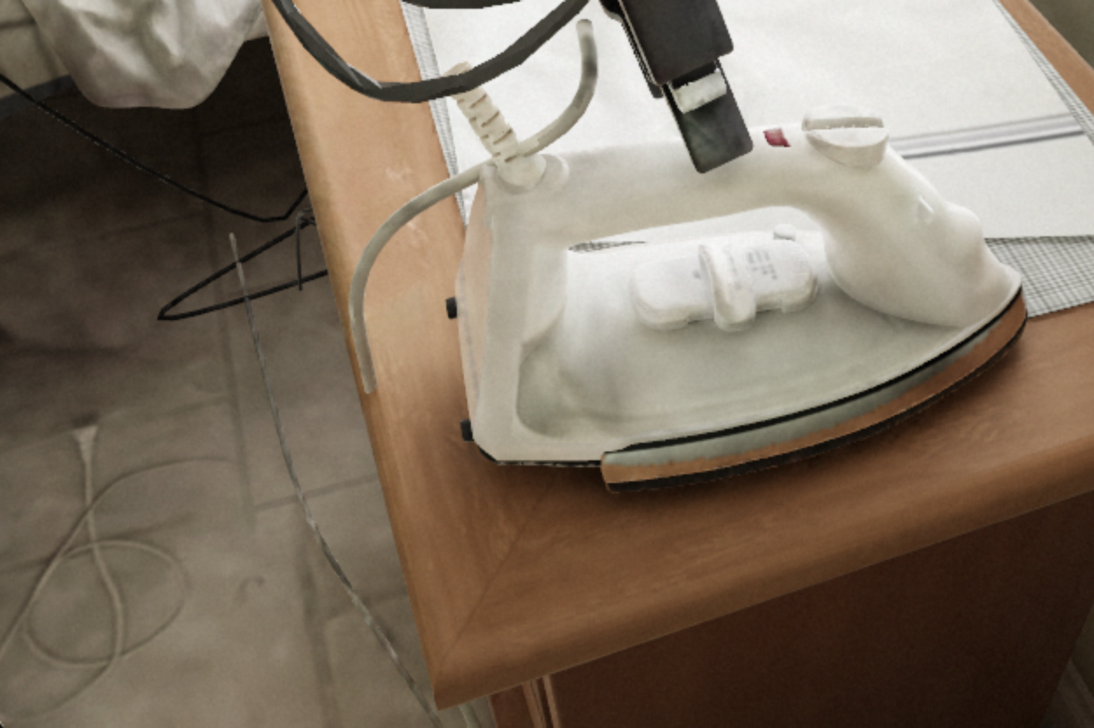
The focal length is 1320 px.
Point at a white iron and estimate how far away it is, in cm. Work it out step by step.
Pixel: (813, 347)
Opposite edges: (455, 285), (1027, 312)
Apparent span = √((1027 − 455)² + (312 − 285)²) = 573 px
True span ≈ 24.2 cm
Depth = focal length × true span / apparent span = 1320 × 24.2 / 573 = 55.7 cm
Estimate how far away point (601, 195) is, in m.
0.471
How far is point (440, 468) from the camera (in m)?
0.554
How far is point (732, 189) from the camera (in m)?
0.478
